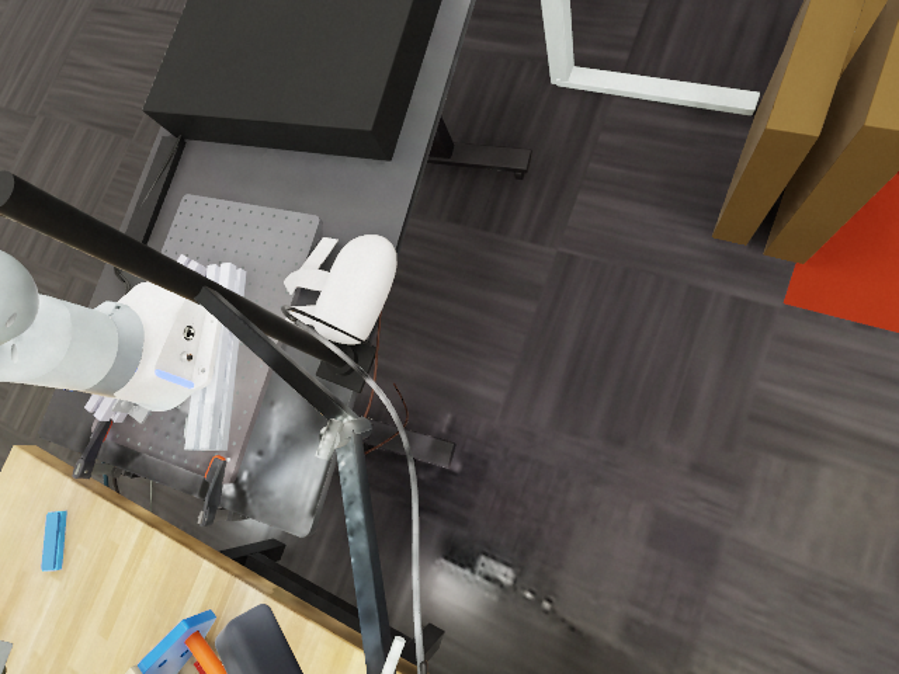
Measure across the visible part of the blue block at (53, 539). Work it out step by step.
Actual size ≈ 9.3 cm
Endpoints: (51, 569), (56, 511)
Size in the image = √((56 - 51)² + (569 - 511)²) = 58 px
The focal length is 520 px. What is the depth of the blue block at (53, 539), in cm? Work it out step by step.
Distance from the camera = focal length · actual size / size in the image = 520 · 9.3 / 58 = 83.4 cm
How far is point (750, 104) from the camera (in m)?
1.482
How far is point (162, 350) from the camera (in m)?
0.751
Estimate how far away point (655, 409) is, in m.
1.404
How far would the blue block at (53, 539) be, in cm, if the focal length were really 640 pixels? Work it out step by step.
Distance from the camera = focal length · actual size / size in the image = 640 · 9.3 / 58 = 102.6 cm
